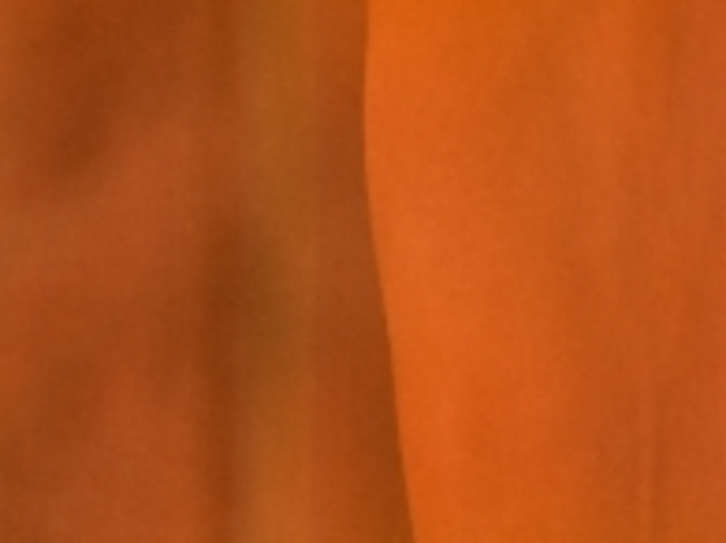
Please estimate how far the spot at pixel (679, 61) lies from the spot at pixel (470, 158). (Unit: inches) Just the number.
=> 1.4
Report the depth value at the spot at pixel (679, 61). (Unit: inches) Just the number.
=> 6.2
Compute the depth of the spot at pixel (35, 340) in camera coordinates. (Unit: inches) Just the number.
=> 10.2
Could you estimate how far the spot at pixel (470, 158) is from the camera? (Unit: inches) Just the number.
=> 7.5
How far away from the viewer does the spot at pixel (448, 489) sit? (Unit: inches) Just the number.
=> 7.4
